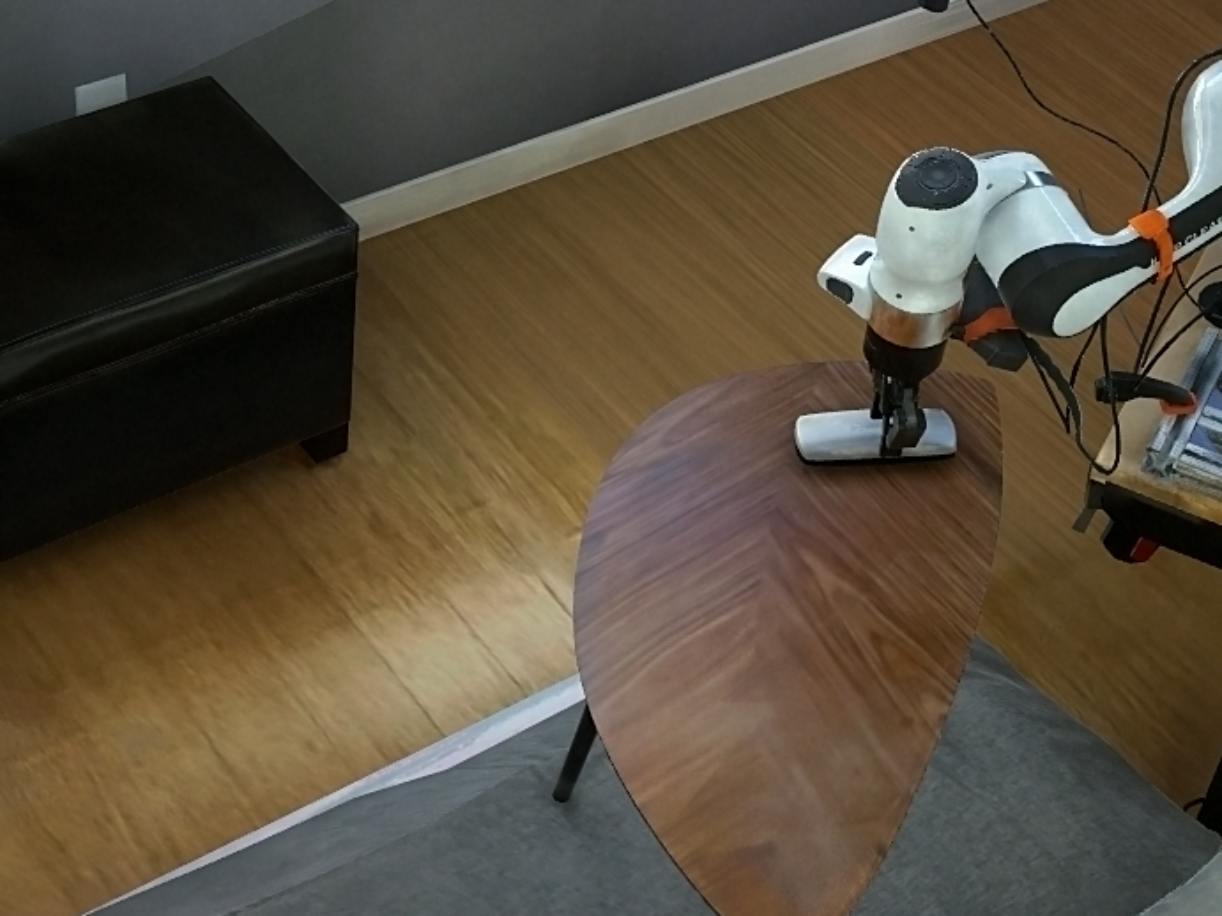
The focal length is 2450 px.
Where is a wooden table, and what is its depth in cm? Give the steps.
Location: (750, 593)
Edges: (580, 679), (928, 766)
Size in the image = √((928 - 580)² + (766 - 679)²) = 359 px
Actual size ≈ 31.8 cm
Distance = focal length × actual size / size in the image = 2450 × 31.8 / 359 = 217.0 cm
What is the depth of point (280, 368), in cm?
354.8
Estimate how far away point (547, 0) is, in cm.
408.1
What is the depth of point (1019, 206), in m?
2.13
